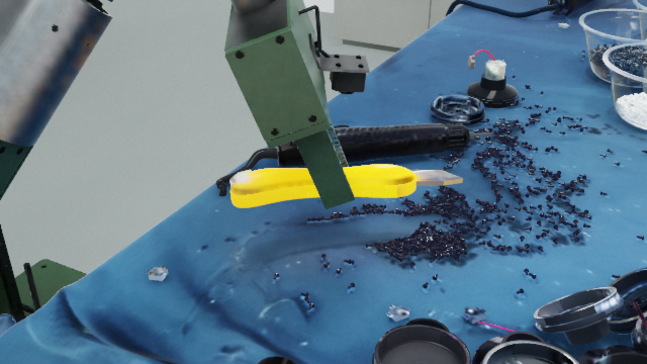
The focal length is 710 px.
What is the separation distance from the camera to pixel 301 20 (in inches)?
19.39

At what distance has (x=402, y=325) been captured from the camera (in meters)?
0.489

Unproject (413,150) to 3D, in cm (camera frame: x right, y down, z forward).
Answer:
(9.1, -3.2, 71.3)

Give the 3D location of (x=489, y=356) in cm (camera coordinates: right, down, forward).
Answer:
(9.9, 10.4, 42.0)

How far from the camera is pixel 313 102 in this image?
43.8 cm

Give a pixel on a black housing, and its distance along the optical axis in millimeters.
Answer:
[498, 89], 843 millimeters

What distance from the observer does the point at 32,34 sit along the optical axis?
37.0cm

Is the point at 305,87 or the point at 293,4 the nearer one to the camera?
the point at 305,87

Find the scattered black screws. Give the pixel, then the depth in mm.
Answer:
(452, 207), 637 mm

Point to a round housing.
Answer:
(586, 311)

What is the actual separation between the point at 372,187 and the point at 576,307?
17.3cm

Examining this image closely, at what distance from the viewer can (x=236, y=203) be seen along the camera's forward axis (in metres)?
0.543

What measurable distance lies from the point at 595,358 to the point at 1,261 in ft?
3.083

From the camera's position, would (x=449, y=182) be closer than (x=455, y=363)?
No

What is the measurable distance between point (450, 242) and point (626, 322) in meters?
0.158

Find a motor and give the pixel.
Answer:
(494, 66)

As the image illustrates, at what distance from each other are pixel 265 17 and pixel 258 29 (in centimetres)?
1.8

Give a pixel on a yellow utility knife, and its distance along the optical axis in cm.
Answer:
(251,192), 53.9 cm

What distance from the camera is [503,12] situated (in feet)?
3.828

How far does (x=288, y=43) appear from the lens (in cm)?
41.6

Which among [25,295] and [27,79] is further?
[25,295]

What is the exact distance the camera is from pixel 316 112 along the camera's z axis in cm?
44.1
